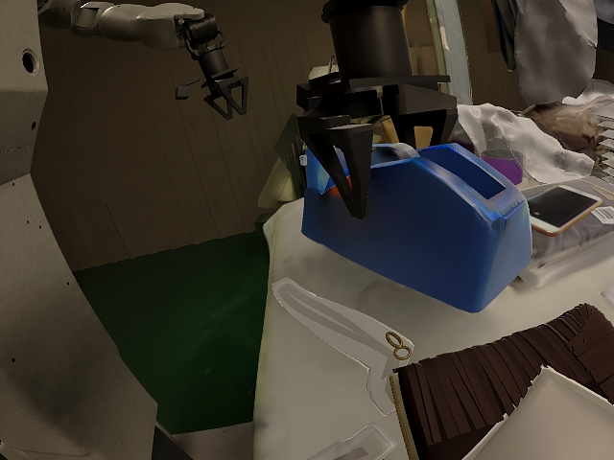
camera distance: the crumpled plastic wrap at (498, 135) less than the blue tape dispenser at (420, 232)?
no
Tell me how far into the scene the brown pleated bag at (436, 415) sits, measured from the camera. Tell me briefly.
Approximately 0.128 meters.
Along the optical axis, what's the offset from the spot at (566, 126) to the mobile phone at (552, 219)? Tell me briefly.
Estimated -0.182 meters.
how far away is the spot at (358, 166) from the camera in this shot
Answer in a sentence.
It's 0.188 meters away.
